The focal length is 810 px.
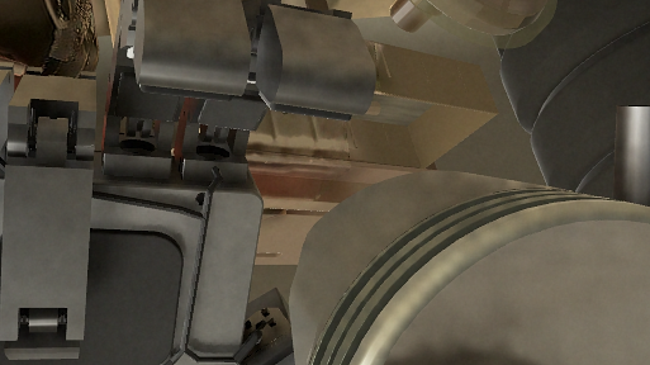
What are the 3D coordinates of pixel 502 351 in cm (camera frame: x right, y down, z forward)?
(2.1, 2.0, 9.6)

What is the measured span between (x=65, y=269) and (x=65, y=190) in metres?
0.025

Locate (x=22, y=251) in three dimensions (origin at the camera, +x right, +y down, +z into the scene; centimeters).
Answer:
(-9.0, 2.0, 24.0)

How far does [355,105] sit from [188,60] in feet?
0.135

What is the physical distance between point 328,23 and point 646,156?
0.294ft

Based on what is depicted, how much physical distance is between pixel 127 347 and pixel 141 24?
17.0 centimetres

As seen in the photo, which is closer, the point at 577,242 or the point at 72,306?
the point at 577,242

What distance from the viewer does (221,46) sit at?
0.171 m

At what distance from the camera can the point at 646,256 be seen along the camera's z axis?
10.0 cm

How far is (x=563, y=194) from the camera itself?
0.356 ft

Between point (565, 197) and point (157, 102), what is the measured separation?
0.194 meters

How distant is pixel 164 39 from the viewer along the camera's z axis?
6.59 inches

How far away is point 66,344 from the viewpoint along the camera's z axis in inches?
10.18

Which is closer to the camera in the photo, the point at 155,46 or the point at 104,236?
the point at 155,46

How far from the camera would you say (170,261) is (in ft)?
0.990

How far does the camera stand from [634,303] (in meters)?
0.100

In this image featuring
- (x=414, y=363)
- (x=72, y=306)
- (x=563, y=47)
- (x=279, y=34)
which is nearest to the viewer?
(x=414, y=363)

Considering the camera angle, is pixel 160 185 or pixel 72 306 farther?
pixel 160 185

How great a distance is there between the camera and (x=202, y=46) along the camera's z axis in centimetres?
17.0

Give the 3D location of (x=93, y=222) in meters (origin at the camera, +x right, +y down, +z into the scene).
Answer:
(-0.084, 0.014, 0.292)

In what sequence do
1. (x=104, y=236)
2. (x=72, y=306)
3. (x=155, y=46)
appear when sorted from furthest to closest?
1. (x=104, y=236)
2. (x=72, y=306)
3. (x=155, y=46)

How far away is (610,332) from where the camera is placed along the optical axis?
0.099 metres

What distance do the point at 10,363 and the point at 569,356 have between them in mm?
255
